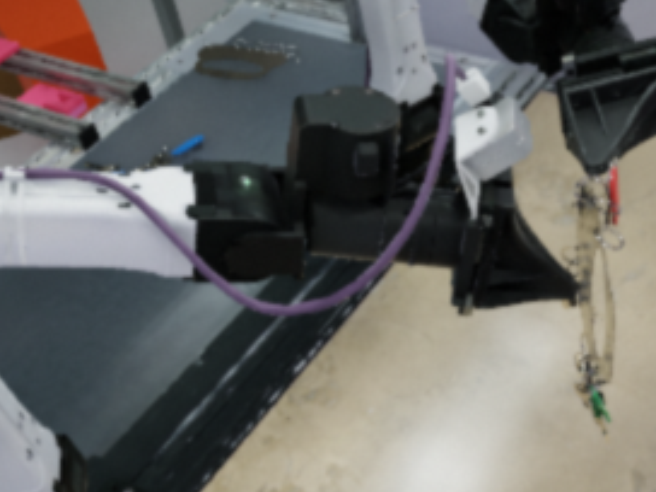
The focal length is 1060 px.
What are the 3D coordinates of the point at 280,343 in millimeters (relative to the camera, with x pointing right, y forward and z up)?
(-50, 1162, -107)

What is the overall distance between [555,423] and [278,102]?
689 millimetres

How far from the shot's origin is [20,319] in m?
1.26

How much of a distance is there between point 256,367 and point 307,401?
0.08 m

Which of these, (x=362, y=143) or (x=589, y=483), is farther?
(x=589, y=483)

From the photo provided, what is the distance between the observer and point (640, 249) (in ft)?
3.86

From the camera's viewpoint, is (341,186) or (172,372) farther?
(172,372)

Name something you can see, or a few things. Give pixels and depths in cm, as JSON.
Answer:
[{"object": "metal key holder plate", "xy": [589, 206], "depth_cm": 76.2}]

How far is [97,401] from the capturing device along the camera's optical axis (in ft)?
3.75

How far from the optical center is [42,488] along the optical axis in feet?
2.80

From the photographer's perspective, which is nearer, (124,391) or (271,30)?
(124,391)

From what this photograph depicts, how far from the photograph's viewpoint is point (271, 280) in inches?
48.69

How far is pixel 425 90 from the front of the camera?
1191mm

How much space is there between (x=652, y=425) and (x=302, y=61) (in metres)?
0.82

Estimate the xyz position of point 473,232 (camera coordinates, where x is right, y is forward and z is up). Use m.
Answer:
(0.099, 0.715, 0.009)

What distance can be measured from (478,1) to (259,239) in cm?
35.9

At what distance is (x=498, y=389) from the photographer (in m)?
1.06

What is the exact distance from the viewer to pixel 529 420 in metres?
1.03
